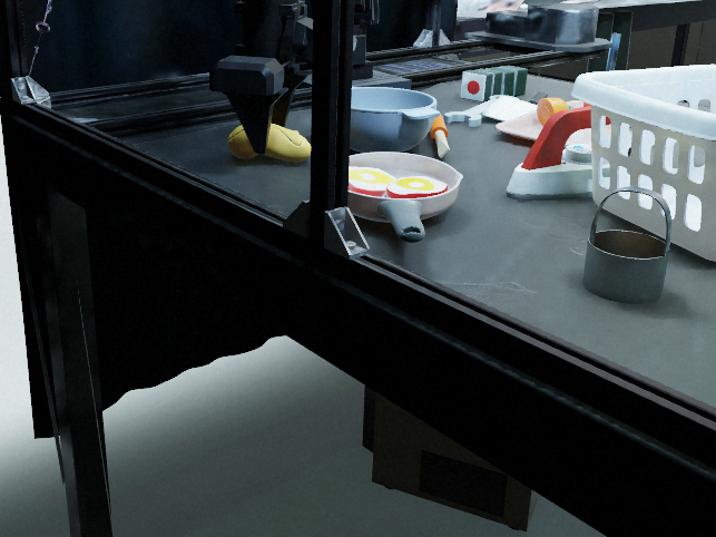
Query: From end to end, how long is the metal container near (635, 263)? Use millimetres. Tell me briefly.
Result: 77 mm or so.
Query: What's the distance to the metal container near (635, 263) from the camera position? Use millimetres. Answer in a sentence.
Result: It's 541 mm away.
Query: Estimate how far the grey wrench near (474, 114) lies from the metal container near (635, 263) in the physical scene. Use millimetres. Tell me briefly.
Result: Estimated: 502 mm.
